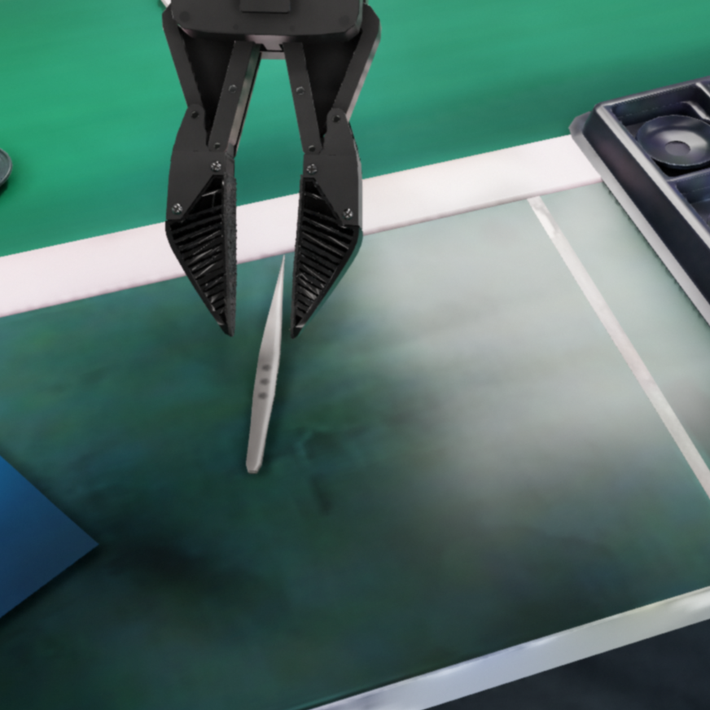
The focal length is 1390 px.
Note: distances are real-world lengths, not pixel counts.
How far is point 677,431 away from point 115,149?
33.7 centimetres

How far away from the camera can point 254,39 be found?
0.587m

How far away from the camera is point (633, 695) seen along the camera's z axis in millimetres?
1310

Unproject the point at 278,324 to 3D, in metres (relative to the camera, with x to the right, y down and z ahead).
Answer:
(-0.035, -0.014, 0.630)

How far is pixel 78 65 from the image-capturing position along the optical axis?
0.797 meters

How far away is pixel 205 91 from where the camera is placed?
602 millimetres

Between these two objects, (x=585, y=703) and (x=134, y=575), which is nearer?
(x=134, y=575)

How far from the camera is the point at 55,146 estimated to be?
743 mm

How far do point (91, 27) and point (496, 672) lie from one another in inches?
19.07

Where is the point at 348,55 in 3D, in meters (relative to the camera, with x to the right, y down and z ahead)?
(-0.003, -0.129, 0.597)

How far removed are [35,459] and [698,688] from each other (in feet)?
2.957

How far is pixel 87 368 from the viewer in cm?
62.1

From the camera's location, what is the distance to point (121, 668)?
51.3cm

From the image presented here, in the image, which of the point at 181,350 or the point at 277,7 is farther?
the point at 181,350

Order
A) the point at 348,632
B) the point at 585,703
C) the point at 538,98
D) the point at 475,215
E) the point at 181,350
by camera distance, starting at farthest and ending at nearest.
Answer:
the point at 585,703, the point at 538,98, the point at 475,215, the point at 181,350, the point at 348,632

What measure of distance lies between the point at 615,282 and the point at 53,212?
28.2 cm

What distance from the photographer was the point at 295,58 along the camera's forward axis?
23.23 inches
